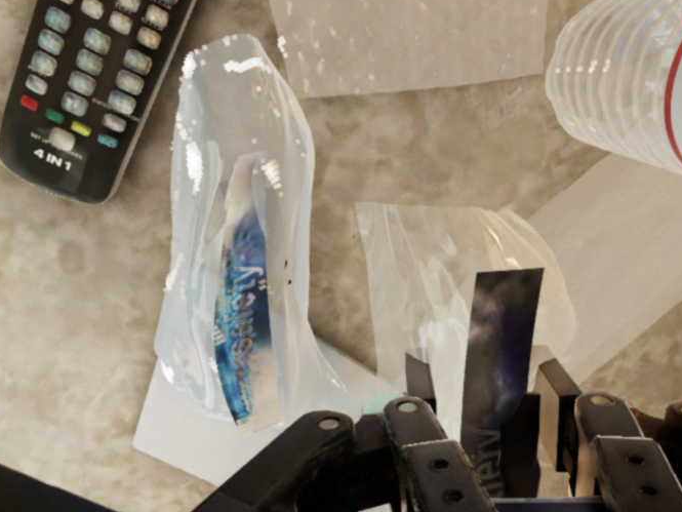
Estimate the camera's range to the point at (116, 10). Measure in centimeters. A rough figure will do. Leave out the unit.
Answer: 21
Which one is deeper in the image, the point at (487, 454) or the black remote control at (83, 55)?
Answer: black remote control at (83, 55)
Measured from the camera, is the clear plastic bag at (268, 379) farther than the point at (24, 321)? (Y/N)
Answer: N
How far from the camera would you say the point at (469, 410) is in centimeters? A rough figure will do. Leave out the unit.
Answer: 14
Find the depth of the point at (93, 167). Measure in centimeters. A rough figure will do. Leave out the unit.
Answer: 23
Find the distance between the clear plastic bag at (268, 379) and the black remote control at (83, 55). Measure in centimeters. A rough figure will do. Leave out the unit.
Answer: 14
